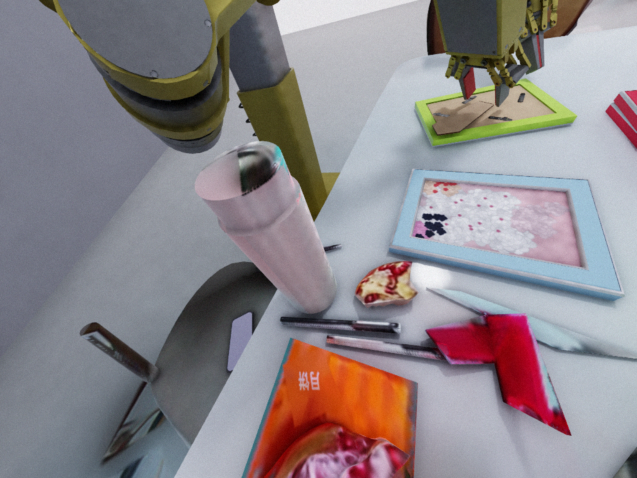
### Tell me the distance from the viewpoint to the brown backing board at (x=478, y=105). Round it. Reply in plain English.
Relative to the camera, the brown backing board at (x=478, y=105) sits at a depth of 0.43 meters.

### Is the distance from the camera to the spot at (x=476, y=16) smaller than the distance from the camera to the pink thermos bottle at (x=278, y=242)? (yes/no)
no

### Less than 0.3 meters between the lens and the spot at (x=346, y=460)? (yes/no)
yes

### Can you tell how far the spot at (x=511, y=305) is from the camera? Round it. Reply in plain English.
From the lens, the spot at (x=511, y=305) is about 0.23 meters away.

